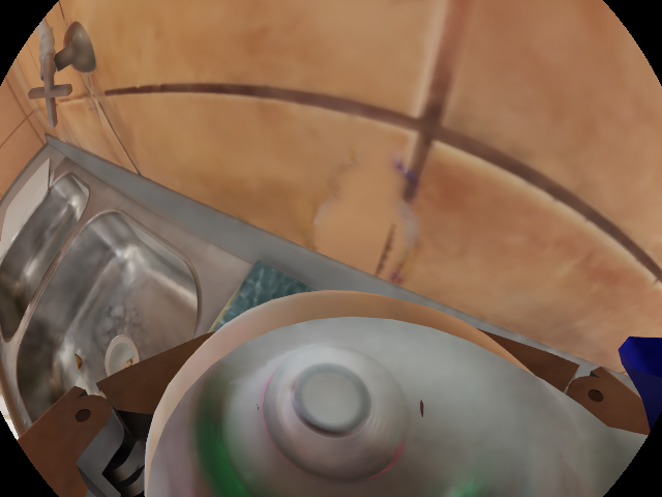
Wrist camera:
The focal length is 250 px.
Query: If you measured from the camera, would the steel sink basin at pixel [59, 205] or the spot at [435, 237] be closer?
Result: Looks like the spot at [435, 237].
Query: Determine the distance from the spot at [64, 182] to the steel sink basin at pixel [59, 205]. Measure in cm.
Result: My estimate is 8.1 cm.
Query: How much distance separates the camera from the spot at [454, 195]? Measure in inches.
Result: Around 4.3 in.
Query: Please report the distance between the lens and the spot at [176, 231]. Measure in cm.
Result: It's 30.7 cm away.
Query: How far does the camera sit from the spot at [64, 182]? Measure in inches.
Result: Maybe 17.0 in.
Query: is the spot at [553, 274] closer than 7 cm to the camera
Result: no
